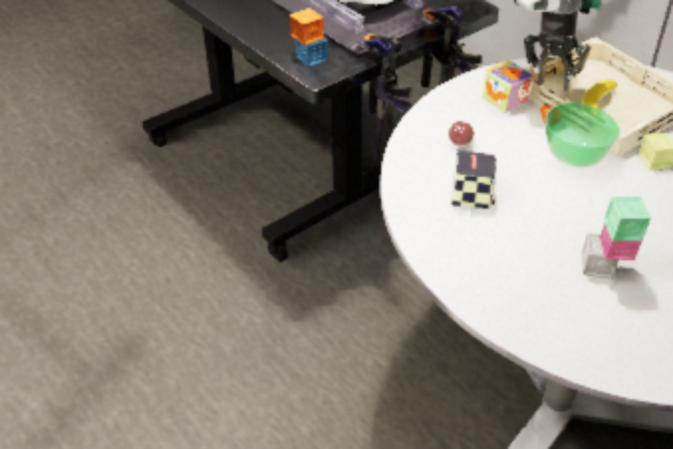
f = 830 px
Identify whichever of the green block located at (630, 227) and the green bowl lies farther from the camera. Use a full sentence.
In terms of distance to the camera, between the green block located at (630, 227) and the green bowl the larger belongs to the green bowl.

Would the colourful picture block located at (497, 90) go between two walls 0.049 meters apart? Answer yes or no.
No

